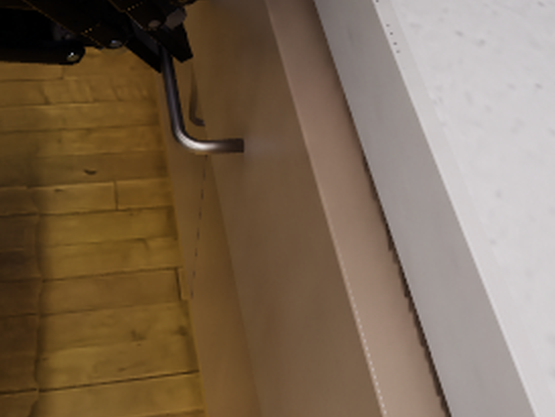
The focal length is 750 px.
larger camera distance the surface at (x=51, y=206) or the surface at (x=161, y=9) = surface at (x=51, y=206)
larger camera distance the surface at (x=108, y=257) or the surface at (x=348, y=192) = surface at (x=108, y=257)
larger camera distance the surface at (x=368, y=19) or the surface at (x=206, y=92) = surface at (x=206, y=92)
